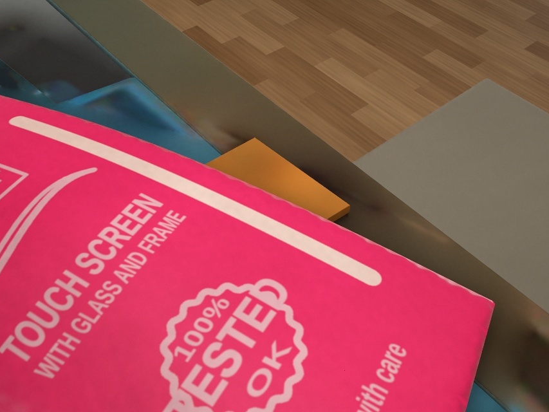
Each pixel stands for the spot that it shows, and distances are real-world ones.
### From point (x=347, y=44), how far is point (x=315, y=125)?
About 36.8 centimeters, straight-line.

### Estimate the distance between the camera and point (x=315, y=125).
Close to 141.4 centimeters.

### What's the camera's distance to point (x=378, y=71)?
156.3 centimeters, roughly.

### What's the straight distance from point (x=387, y=403) over to point (x=452, y=133)?
I get 72.2 centimeters.

### Could you estimate how far point (x=345, y=224) is from the camera?
Point (x=345, y=224) sits about 16.6 centimeters away.

### Point (x=387, y=403) or point (x=347, y=44), farther from camera?
Point (x=347, y=44) sits farther back.

### How much farther into the scene does point (x=452, y=133) lie than point (x=348, y=342)?
That's about 66.5 centimeters.

### Let me check the distance from point (x=348, y=342) to point (x=345, y=224).
Roughly 4.8 centimeters in a straight line.

